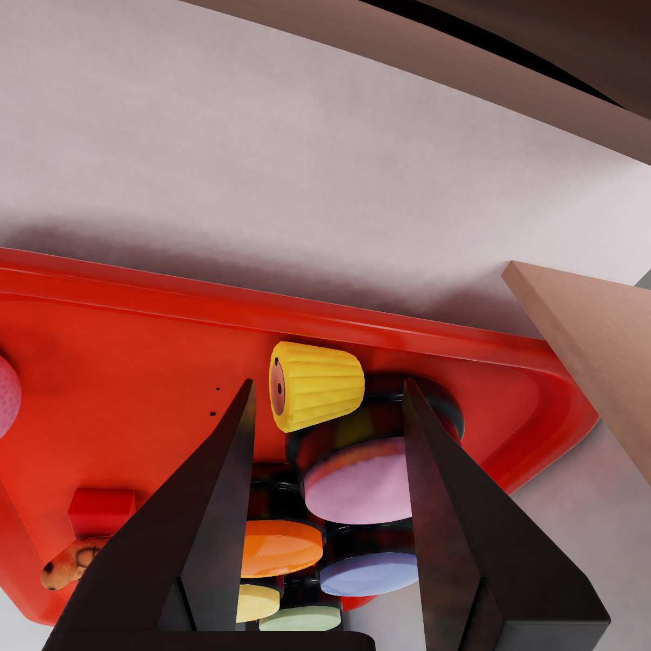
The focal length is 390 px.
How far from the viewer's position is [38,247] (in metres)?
0.14

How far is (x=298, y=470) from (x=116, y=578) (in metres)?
0.10

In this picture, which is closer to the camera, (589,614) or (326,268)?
(589,614)

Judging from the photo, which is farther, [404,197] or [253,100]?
[404,197]

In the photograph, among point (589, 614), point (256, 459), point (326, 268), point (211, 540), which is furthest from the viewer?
point (256, 459)

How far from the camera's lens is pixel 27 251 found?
0.11 m

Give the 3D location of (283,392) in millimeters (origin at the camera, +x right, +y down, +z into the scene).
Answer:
(-14, 23, 132)

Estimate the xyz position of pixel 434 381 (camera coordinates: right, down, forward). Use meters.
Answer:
(0.047, 0.024, 0.169)

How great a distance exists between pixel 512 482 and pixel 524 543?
6.38 inches

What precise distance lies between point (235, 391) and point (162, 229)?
0.230 feet

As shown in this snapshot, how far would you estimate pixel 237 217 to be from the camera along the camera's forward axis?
138 millimetres

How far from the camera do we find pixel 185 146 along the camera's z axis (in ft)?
0.40

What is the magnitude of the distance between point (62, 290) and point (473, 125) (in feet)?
0.43

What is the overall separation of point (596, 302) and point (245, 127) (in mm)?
144

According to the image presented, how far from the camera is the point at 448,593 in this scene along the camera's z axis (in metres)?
0.10

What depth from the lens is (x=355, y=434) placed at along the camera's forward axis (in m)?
0.15

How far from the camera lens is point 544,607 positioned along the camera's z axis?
74 millimetres

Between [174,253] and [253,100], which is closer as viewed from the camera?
[253,100]

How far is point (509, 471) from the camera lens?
22.5cm

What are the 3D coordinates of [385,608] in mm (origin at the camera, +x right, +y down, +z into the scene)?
(58, 273, 376)

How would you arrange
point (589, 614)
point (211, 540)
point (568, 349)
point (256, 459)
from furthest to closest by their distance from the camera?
point (256, 459), point (568, 349), point (211, 540), point (589, 614)

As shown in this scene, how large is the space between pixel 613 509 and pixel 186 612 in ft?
0.63

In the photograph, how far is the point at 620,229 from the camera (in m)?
0.16
